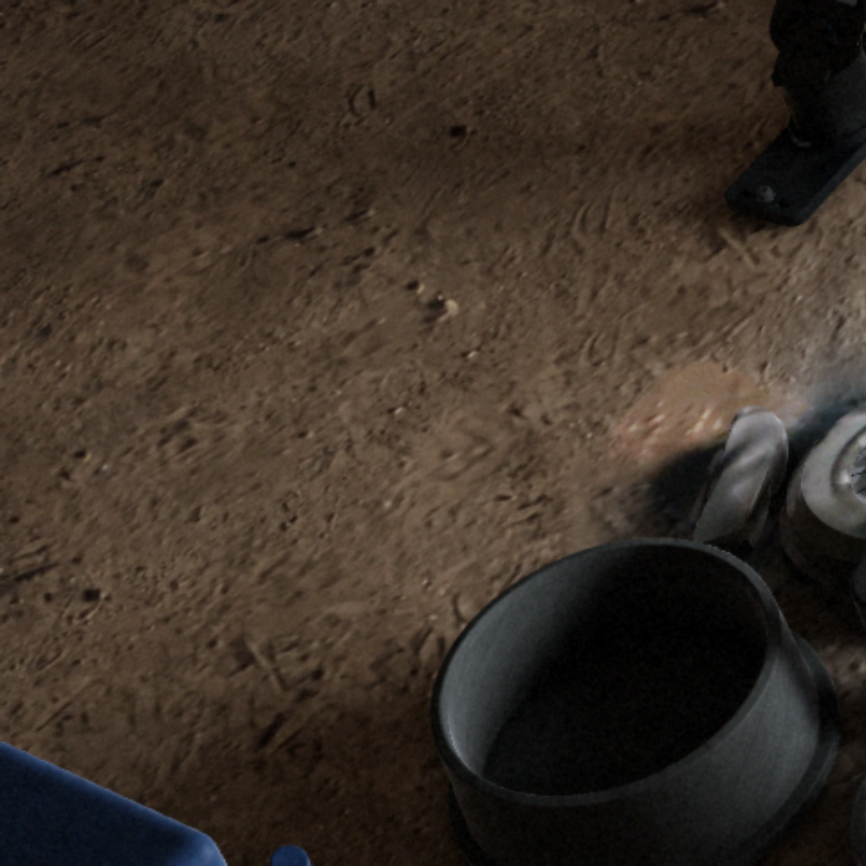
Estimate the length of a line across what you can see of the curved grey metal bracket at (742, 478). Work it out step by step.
Actual size ≈ 4.0 cm
Edge pixels: (717, 470), (775, 490)
Apparent size = √((775 − 717)² + (490 − 470)²) = 61 px
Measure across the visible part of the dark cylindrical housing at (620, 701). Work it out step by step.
Actual size ≈ 24.8 cm
Edge pixels: (431, 701), (838, 701)
Apparent size = 838 − 431 = 407 px
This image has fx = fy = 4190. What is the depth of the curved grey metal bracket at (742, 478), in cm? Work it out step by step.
Distance from the camera = focal length × actual size / apparent size = 4190 × 4.0 / 61 = 274.8 cm
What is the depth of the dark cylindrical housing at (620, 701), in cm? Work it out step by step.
Distance from the camera = focal length × actual size / apparent size = 4190 × 24.8 / 407 = 255.3 cm
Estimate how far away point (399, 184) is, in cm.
310.8
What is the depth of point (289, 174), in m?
3.17
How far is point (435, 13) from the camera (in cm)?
326.1
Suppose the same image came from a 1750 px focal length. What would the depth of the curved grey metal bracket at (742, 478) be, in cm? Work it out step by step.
Distance from the camera = focal length × actual size / apparent size = 1750 × 4.0 / 61 = 114.8 cm
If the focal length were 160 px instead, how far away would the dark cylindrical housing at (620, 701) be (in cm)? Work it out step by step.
Distance from the camera = focal length × actual size / apparent size = 160 × 24.8 / 407 = 9.7 cm
